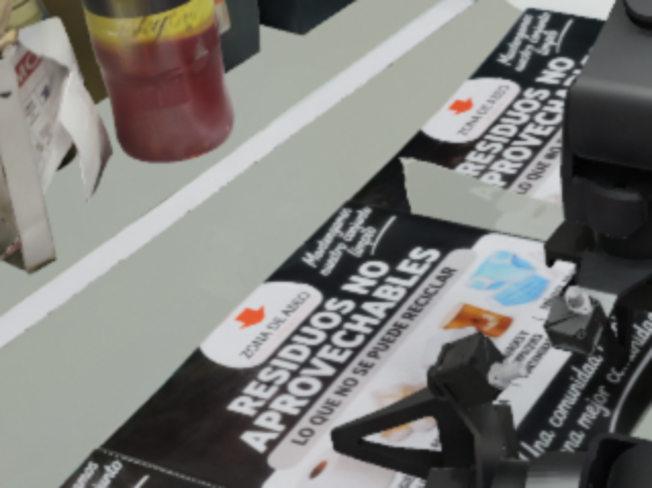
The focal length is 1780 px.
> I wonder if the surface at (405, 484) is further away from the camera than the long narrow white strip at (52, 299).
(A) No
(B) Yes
A
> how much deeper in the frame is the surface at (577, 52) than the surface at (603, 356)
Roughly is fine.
1 foot
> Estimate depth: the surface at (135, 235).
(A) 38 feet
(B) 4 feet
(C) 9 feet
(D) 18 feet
B
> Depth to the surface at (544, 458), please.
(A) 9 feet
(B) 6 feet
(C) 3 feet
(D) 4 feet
C
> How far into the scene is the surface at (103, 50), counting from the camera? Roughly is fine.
4 feet
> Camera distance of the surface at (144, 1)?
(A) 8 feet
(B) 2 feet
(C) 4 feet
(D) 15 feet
C
